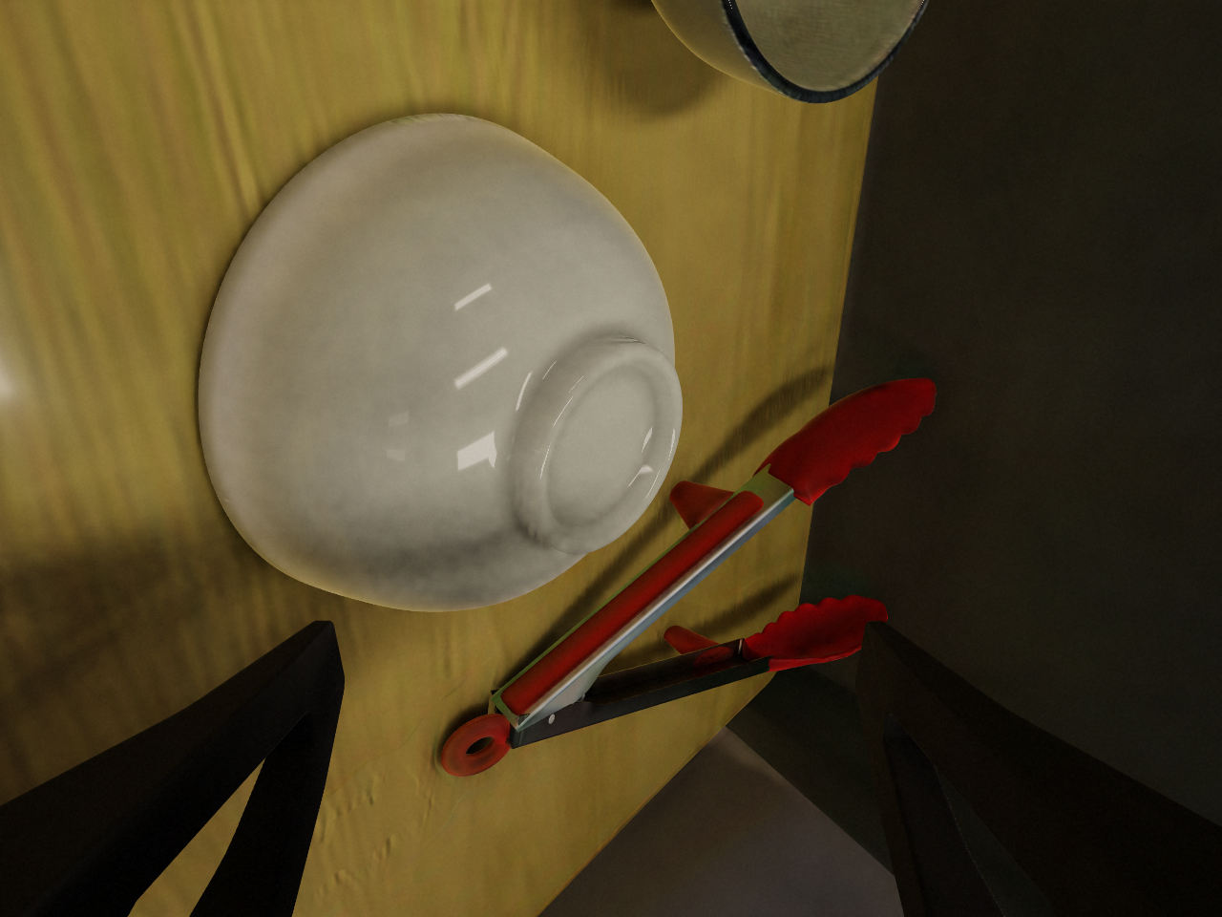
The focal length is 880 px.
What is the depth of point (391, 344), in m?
0.17
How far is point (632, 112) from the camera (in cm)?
26.2
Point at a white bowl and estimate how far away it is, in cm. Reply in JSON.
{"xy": [439, 463], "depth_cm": 17.8}
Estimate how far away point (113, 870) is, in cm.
8.2
